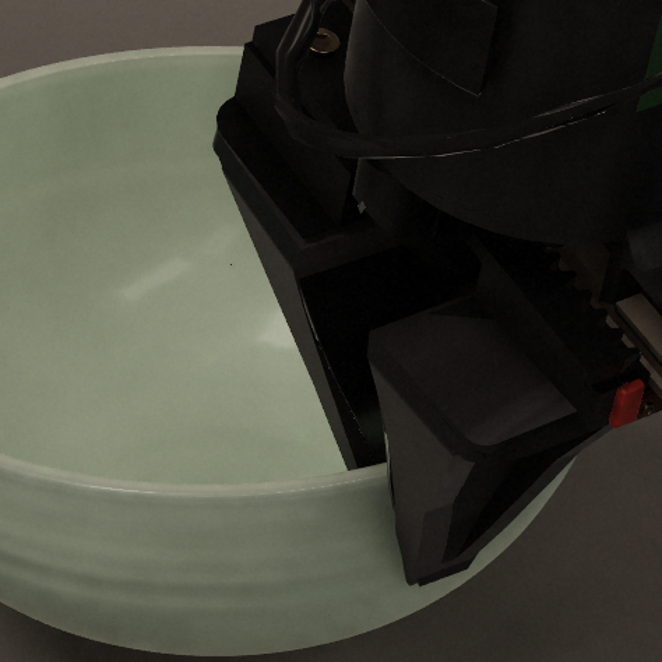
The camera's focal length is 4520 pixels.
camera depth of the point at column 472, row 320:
63.6 centimeters.
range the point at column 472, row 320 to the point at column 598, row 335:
2.4 centimeters.
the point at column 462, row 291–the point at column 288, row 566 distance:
5.1 centimeters.
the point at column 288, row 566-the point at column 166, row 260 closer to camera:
The point at column 288, row 566.
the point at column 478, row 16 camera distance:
58.7 centimeters.
